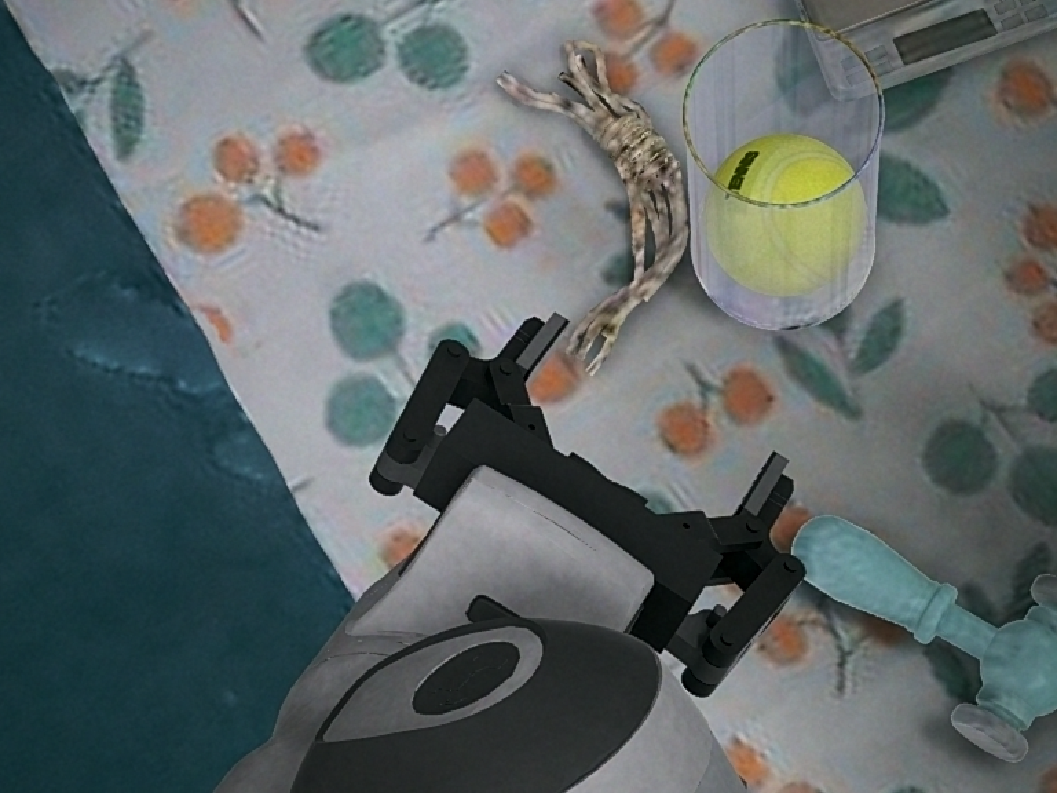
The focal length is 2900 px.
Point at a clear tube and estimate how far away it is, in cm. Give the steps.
Pixel: (808, 276)
Edges: (688, 174), (877, 174)
Span in pixels = 877 - 688 = 189 px
True span ≈ 7.2 cm
Depth = focal length × true span / span in pixels = 2900 × 7.2 / 189 = 110.5 cm
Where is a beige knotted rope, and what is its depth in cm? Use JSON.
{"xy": [657, 159], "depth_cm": 124.4}
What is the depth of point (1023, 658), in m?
1.142
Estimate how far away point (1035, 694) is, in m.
1.143
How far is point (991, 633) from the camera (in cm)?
115.8
